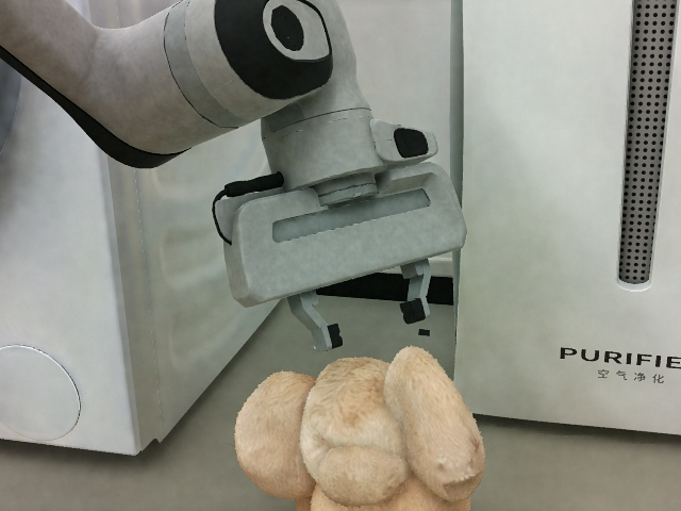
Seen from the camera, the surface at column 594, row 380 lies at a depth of 97.8 cm.
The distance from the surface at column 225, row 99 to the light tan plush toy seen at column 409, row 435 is 28.4 cm.
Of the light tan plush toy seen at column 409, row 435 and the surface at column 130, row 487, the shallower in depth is the light tan plush toy seen at column 409, row 435.
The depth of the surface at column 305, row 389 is 78.5 cm.
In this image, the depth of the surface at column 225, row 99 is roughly 64.7 cm.
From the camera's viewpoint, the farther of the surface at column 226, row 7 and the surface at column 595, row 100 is the surface at column 595, row 100.
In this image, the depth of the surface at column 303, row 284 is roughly 70.5 cm.
